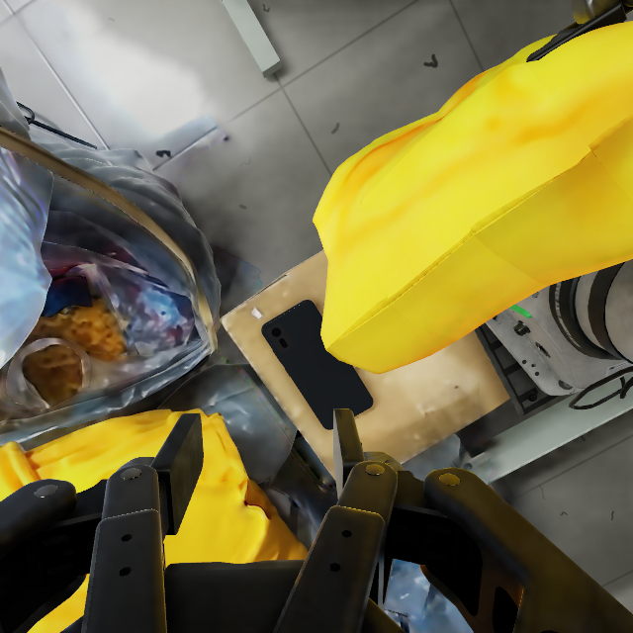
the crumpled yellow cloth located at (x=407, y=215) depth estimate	19.2 centimeters
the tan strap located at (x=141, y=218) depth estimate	63.0 centimeters
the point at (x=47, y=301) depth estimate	60.3 centimeters
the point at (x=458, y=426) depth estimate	61.6 centimeters
